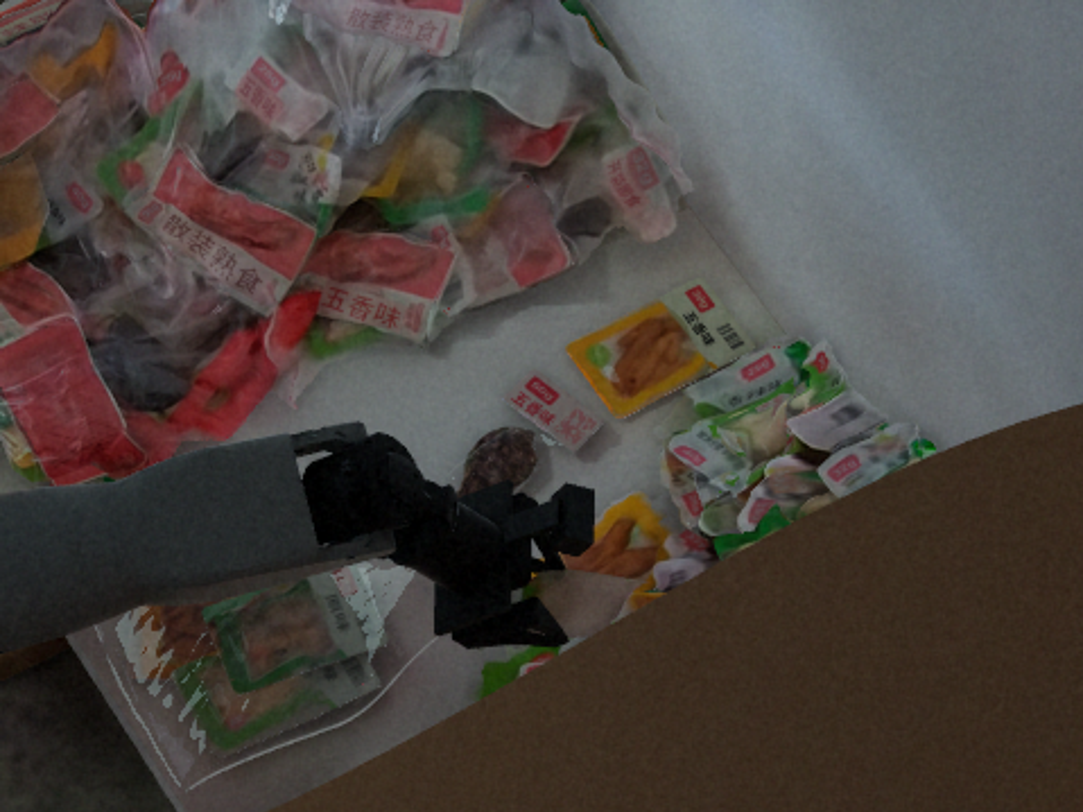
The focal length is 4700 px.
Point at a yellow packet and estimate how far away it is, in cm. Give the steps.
Position in the image: (656, 338)
Opposite edges: (590, 383), (729, 311)
Apparent size = sqrt((729 - 590)**2 + (383 - 311)**2) = 157 px
Actual size ~ 12.8 cm
Depth = focal length * actual size / apparent size = 4700 * 12.8 / 157 = 383.2 cm
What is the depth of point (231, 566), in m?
3.148
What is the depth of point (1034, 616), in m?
2.705
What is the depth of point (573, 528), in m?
3.243
